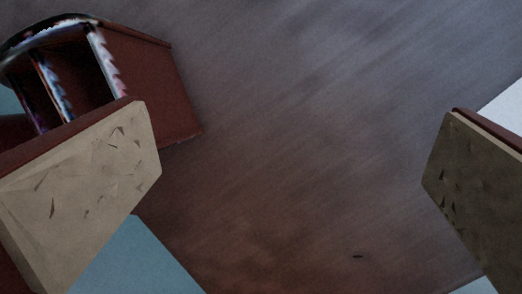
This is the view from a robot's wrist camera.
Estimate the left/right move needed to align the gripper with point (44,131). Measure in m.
About 0.209m to the left, I think.

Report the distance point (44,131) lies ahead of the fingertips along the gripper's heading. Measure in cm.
12.7cm along the approach axis.

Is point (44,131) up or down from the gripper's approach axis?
The gripper should go down.

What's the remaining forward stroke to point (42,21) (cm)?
11.1cm forward.

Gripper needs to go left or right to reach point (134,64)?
Left, I think.

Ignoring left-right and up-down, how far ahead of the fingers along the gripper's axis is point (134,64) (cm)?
About 14.7cm, forward only.

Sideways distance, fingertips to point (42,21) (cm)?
It's 15.6cm to the left.

